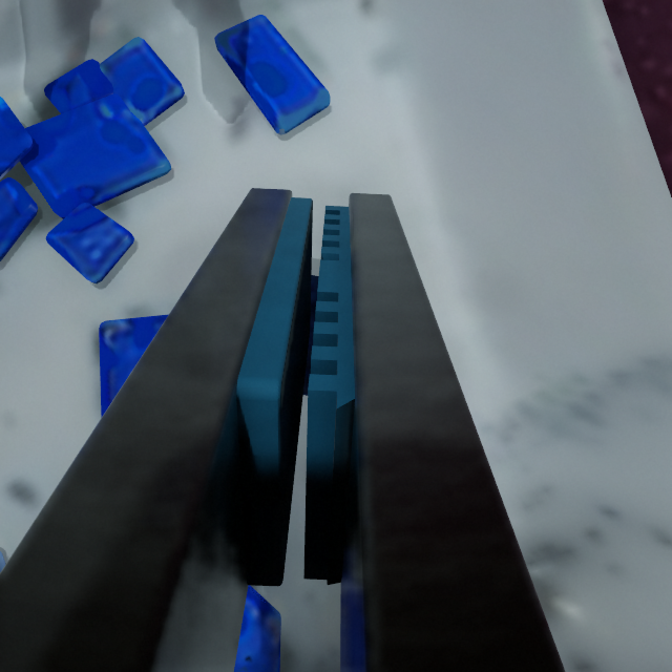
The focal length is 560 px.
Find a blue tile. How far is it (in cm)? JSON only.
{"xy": [116, 161], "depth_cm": 9.1}
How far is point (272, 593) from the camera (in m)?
0.09
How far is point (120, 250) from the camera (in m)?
0.09
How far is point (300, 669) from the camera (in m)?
0.08
